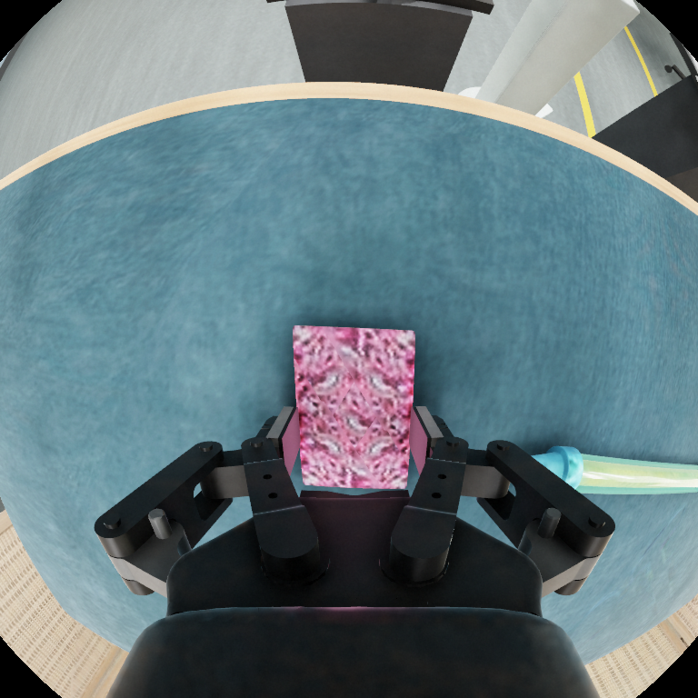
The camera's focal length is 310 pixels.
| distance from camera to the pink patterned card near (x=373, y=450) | 15.4 cm |
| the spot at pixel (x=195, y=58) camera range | 75.6 cm |
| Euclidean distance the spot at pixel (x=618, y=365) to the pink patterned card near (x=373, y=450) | 17.3 cm |
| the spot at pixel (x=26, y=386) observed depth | 17.5 cm |
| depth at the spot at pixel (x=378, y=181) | 14.6 cm |
